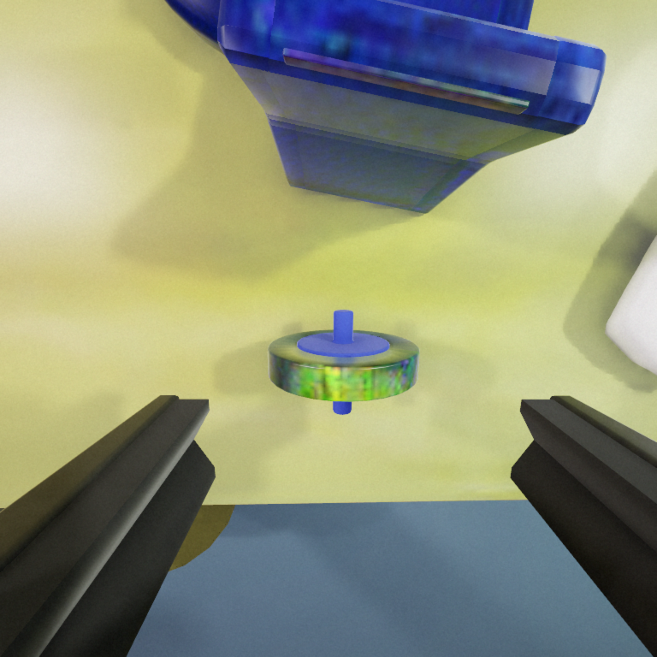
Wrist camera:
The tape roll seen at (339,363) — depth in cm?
11.0 centimetres.
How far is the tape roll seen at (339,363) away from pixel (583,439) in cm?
6.6 centimetres.
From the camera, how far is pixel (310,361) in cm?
11.2 centimetres.
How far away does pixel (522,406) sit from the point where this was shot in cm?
7.9 centimetres.
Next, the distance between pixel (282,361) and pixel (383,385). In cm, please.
3.5 centimetres.
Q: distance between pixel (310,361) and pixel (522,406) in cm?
6.2 centimetres.
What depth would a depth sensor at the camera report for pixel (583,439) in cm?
6.2 centimetres.
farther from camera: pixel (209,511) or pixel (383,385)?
Pixel (209,511).
